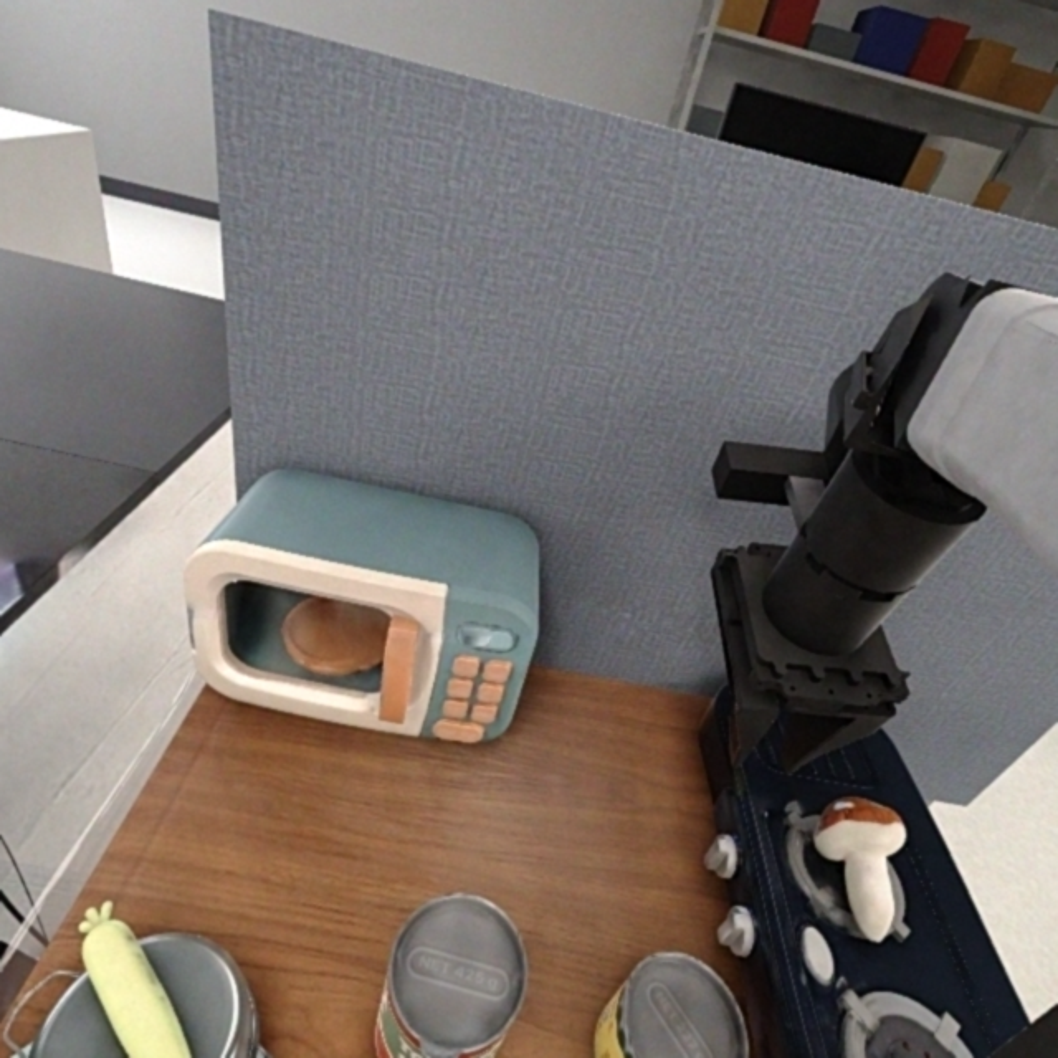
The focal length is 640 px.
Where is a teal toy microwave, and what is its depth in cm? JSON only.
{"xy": [362, 566], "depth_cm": 41.4}
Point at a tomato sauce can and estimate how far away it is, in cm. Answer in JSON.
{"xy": [435, 981], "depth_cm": 30.5}
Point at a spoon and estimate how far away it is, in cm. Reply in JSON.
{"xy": [136, 1017], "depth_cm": 28.5}
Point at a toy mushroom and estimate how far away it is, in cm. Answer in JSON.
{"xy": [853, 837], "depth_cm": 41.1}
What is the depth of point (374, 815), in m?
0.441
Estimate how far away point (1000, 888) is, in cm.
129.2
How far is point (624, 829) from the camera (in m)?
0.473
